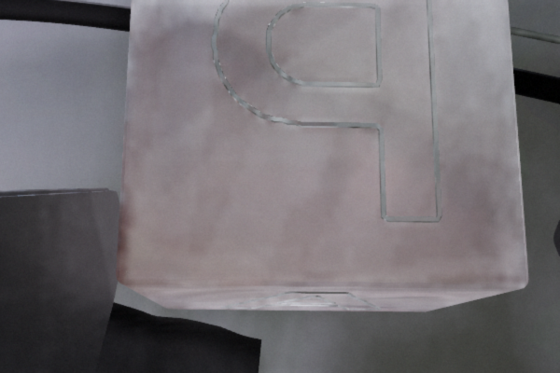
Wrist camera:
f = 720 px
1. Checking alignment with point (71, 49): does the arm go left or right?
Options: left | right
left
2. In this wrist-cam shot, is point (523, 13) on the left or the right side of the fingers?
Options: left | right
right
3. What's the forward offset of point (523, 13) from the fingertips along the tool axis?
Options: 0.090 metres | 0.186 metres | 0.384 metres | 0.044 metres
0.044 metres
